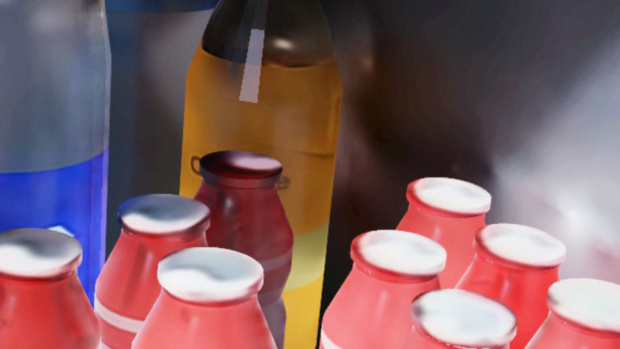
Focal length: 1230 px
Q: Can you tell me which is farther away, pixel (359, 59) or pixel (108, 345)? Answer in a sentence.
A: Measured from the camera, the farther of pixel (359, 59) and pixel (108, 345) is pixel (359, 59).
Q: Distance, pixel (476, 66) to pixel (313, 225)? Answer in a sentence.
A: The distance from pixel (476, 66) to pixel (313, 225) is 85 mm.
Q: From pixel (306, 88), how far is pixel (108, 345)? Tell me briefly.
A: Straight-line distance, pixel (306, 88) to pixel (108, 345): 119 mm.
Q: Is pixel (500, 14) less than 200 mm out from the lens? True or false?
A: False.
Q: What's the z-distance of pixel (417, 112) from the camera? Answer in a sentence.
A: Pixel (417, 112) lies at roughly 457 mm from the camera.
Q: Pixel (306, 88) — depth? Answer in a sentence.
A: The photo places pixel (306, 88) at a depth of 434 mm.
